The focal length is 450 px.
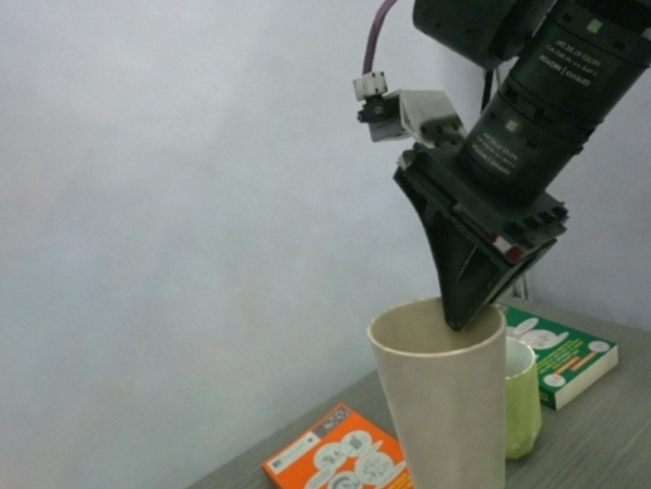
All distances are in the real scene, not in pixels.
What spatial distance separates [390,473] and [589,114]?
41.5 centimetres

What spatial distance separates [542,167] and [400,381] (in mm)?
149

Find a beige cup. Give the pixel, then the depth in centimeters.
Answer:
[420,366], 26.5 centimeters

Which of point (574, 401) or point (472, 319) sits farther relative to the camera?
point (574, 401)

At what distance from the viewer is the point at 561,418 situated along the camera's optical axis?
55.4 cm

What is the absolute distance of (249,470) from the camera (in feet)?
1.935

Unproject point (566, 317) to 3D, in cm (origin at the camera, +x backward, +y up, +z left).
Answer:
(-74.5, -11.7, -38.6)

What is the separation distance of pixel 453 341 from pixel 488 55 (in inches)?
7.74

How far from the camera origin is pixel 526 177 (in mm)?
261

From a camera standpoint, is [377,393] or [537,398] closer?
[537,398]

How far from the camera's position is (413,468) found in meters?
0.307

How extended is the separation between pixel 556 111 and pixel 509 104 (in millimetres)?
24

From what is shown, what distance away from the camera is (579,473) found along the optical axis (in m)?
0.481

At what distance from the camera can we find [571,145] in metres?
0.249

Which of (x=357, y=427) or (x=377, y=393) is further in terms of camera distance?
(x=377, y=393)

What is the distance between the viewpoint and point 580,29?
8.57 inches

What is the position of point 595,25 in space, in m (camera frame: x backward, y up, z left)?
(-0.213, 0.102, -0.126)

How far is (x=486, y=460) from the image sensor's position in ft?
0.943
